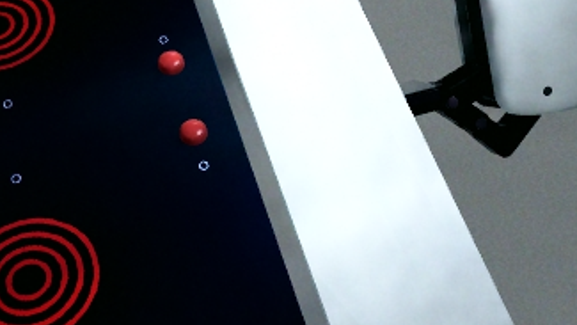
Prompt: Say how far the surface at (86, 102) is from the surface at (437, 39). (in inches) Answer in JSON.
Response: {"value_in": 44.5}

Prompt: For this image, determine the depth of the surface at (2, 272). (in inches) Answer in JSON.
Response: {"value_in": 11.8}

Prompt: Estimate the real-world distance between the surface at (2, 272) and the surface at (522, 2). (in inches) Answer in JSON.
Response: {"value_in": 10.5}

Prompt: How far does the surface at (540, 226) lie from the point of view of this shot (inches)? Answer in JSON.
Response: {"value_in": 47.9}

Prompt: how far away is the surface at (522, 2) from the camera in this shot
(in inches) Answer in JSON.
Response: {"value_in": 16.2}

